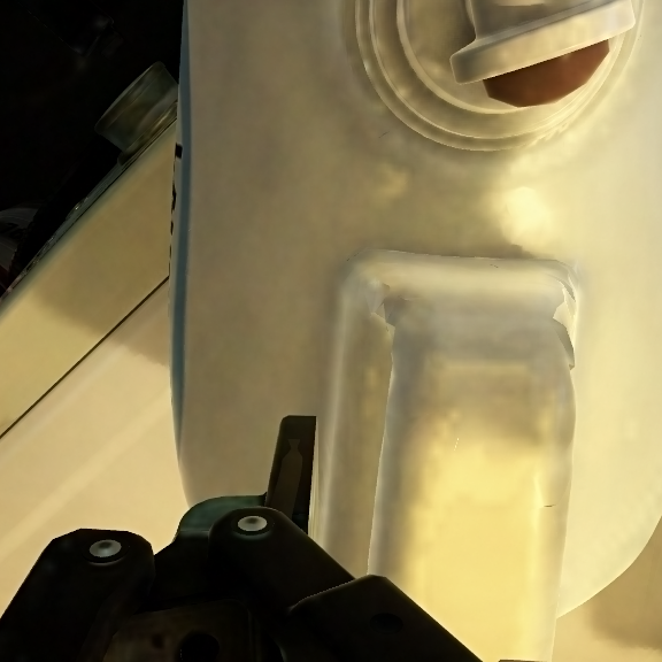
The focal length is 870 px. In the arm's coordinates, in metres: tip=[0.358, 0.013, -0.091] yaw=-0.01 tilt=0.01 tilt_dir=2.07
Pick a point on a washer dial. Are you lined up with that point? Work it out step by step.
Washer dial: pixel (160, 95)
Going straight down, the gripper lands at: (505, 438)
Offset right in the picture ≈ -0.132 m
Offset up in the picture ≈ 0.050 m
Picture right, in the arm's axes = (cos(yaw), sin(yaw)) = (cos(-0.01), sin(-0.01)) = (1.000, -0.010)
Picture up, in the arm's axes = (-sin(yaw), cos(yaw)) = (0.010, 1.000)
Move = offset right · picture right + offset up · picture up = -0.132 · (1.000, -0.010) + 0.050 · (0.010, 1.000) = (-0.132, 0.051) m
New position = tip + move = (0.358, 0.013) + (-0.132, 0.051) = (0.226, 0.064) m
Length of the move = √((-0.132)² + 0.051²) = 0.142 m
Lined up (within 0.02 m)? 0.142 ≥ 0.02, so no
